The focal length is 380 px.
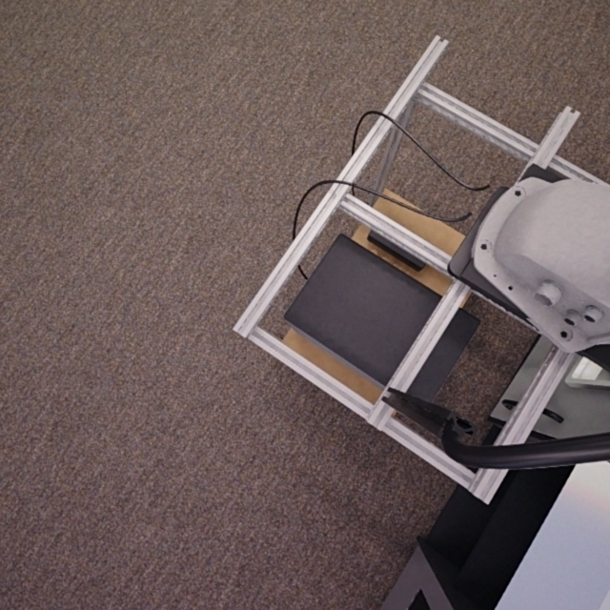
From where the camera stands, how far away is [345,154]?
3.507ft

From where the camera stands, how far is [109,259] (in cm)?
105.0

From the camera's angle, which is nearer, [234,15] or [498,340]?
[498,340]

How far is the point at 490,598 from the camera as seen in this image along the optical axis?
71.8 cm

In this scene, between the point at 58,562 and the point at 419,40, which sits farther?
the point at 419,40

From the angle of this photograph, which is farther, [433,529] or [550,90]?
[550,90]

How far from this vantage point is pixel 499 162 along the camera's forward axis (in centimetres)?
104.9

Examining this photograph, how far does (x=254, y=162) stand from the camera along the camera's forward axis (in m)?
1.08

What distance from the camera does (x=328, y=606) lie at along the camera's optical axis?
2.972 feet

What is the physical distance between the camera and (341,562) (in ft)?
3.01

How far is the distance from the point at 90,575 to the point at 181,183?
103.4 cm

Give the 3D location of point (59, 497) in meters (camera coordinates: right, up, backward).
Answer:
(-0.623, -0.488, -0.964)

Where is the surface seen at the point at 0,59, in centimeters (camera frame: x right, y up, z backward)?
(-92.5, 74.6, -115.4)

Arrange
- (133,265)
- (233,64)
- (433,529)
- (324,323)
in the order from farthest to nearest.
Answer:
1. (233,64)
2. (133,265)
3. (433,529)
4. (324,323)

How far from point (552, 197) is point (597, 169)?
875 millimetres

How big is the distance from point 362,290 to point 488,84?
35.86 inches

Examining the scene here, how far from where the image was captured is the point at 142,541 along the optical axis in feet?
3.09

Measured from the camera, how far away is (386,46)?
111.3 cm

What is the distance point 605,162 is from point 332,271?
971 mm

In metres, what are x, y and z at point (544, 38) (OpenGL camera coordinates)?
(0.693, 0.770, -1.098)

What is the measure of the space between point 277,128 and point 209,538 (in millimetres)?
1104

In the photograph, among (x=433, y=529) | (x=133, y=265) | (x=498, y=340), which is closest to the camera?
(x=433, y=529)

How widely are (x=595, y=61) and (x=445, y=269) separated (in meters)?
1.08
